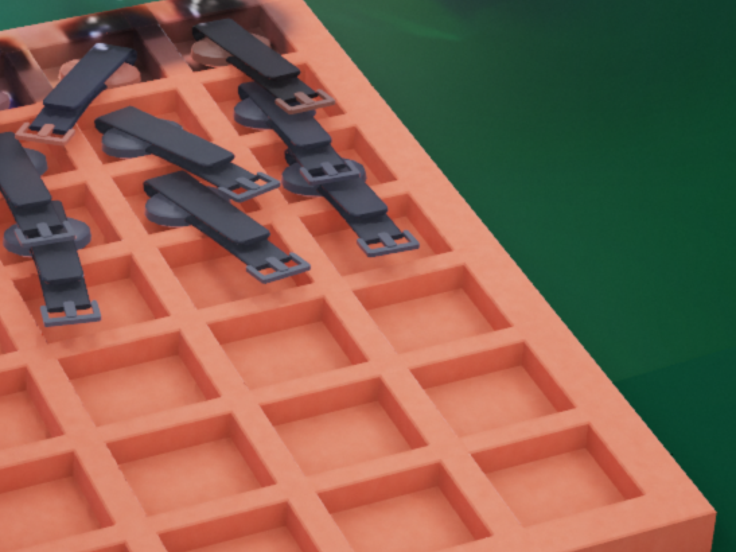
Q1. Tell me the distance from the camera to the surface at (437, 256). Measure in metres. Roughly is fine. Reply in plain English.
A1. Depth: 1.5 m.

Q2. Between the surface at (180, 260) and the surface at (721, 504), how far is it? Measure in metres. Roughly is fine. Reply in plain English.
A2. The distance is about 0.3 m.

Q3. What's the depth to the surface at (715, 408)? Measure in metres. Roughly is fine. Reply in plain English.
A3. Estimated at 1.4 m.

Q4. Determine whether the surface at (721, 504) is positioned at a distance of less than 0.8 m from the camera.
A4. No.

Q5. What's the distance to the surface at (443, 178) from the camera position? Measure in metres. Roughly is fine. Reply in plain English.
A5. Roughly 1.5 m.

